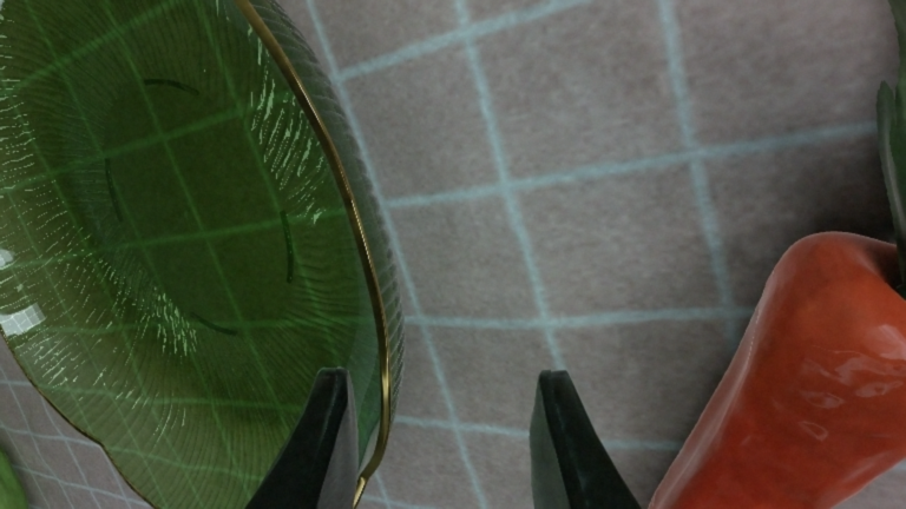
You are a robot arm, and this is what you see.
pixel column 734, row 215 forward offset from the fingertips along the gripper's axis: 3.4 cm
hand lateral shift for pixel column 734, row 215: right: 6.4 cm
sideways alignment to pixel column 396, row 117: left: 1.4 cm
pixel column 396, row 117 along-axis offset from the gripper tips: 8.2 cm
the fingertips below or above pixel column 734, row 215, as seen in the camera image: below
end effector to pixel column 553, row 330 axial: 4.2 cm
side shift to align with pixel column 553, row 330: right: 2.9 cm
